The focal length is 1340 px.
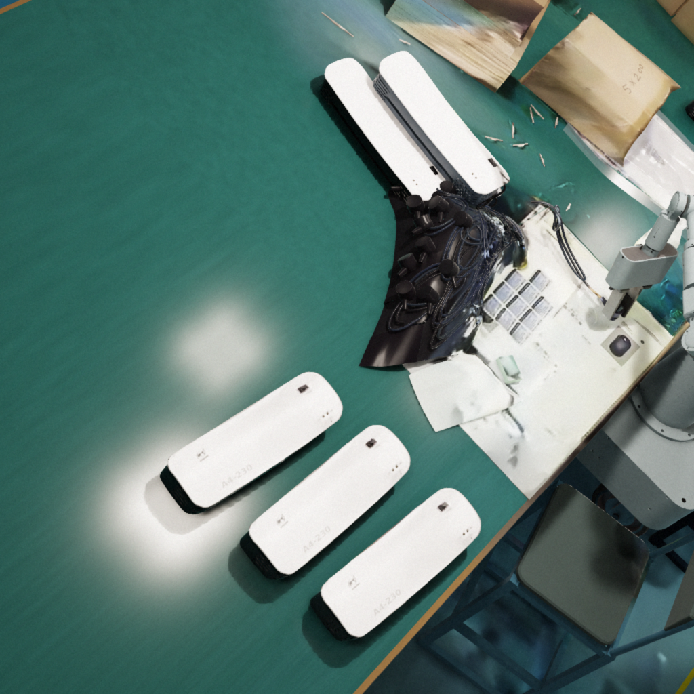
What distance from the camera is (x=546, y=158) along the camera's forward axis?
3.22m

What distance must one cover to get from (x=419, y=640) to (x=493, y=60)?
4.643ft

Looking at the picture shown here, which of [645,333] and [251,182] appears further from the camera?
[645,333]

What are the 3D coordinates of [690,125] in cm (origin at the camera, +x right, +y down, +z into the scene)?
(90.6, -58.6, 353.4)

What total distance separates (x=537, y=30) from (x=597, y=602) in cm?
146.0

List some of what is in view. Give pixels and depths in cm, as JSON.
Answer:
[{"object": "chair", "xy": [583, 591], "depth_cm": 298.9}, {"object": "white sheet", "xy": [471, 385], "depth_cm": 273.2}]

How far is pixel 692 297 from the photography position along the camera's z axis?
2639 mm

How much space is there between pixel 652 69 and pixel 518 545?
1.23 metres

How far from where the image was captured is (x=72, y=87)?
2699 mm

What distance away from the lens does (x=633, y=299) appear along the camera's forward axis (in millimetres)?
2974

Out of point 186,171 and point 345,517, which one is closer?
point 345,517

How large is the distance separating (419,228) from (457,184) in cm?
15.7

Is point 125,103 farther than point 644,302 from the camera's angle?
No

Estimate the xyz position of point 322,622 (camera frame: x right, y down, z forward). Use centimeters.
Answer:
(-4.3, 48.3, 234.6)

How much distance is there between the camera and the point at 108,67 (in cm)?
276.5

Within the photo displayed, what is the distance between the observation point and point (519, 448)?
8.977ft

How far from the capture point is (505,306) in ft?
9.56

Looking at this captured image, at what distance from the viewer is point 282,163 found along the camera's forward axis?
284.3 centimetres
